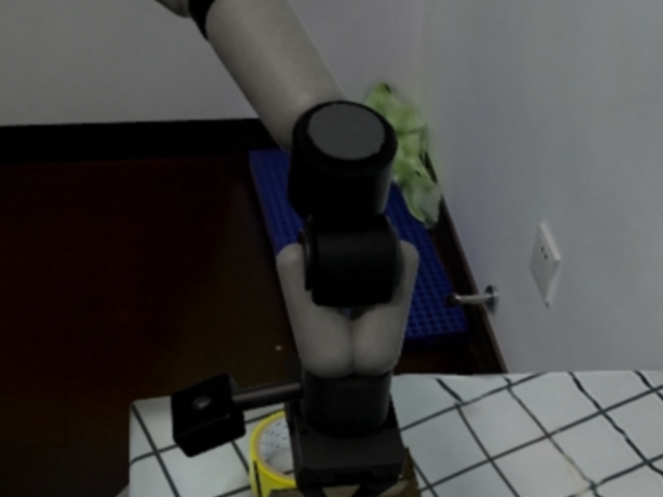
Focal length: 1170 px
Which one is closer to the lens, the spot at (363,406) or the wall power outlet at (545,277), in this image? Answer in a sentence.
Checking the spot at (363,406) against the wall power outlet at (545,277), the one with less depth is the spot at (363,406).
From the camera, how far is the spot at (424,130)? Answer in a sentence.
The camera's distance to the spot at (424,130) comes out to 2.34m.
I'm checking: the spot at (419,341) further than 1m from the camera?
yes
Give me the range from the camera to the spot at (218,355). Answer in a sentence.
Judging by eye, the spot at (218,355) is 2.01m from the camera.
